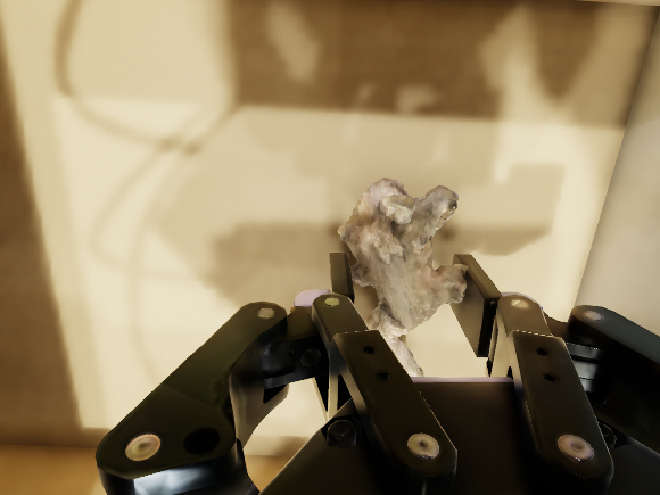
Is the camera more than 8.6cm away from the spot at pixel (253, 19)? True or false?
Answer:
True
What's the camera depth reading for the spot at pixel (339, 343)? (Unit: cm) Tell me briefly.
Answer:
Seen from the camera, the spot at pixel (339, 343) lies at a depth of 9.8cm.
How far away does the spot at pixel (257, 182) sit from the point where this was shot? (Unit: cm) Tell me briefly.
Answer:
Along the camera's viewing axis, the spot at pixel (257, 182) is 17.9cm out.
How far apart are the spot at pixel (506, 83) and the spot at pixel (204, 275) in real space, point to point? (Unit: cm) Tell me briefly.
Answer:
As the crow flies, the spot at pixel (506, 83) to the spot at pixel (204, 275) is 14.8cm.
